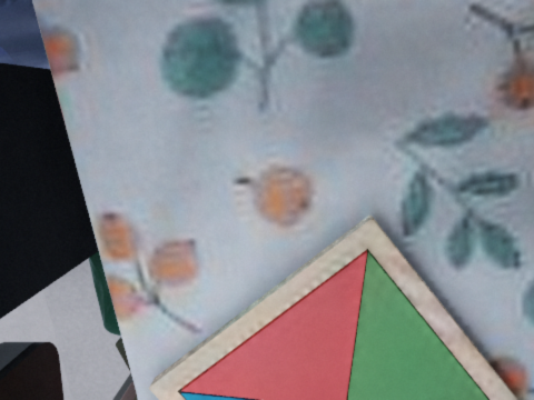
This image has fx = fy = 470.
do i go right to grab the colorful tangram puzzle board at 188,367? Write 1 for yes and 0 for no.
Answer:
0
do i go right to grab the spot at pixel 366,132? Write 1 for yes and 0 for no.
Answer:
1
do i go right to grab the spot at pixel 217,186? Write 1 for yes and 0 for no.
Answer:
0
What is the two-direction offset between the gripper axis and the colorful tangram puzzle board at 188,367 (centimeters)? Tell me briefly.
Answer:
You'd move 5.2 centimetres left and 6.0 centimetres down.
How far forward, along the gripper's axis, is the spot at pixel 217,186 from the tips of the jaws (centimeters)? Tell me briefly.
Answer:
11.0 centimetres along the approach axis.
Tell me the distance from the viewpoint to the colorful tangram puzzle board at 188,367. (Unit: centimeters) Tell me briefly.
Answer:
It's 19.9 centimetres away.
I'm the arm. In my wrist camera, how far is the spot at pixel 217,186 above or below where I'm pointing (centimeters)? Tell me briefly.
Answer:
Around 1.6 centimetres up, I think.
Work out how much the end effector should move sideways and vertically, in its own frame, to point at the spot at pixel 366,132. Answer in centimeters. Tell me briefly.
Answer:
You'd move 2.2 centimetres right and 3.7 centimetres up.
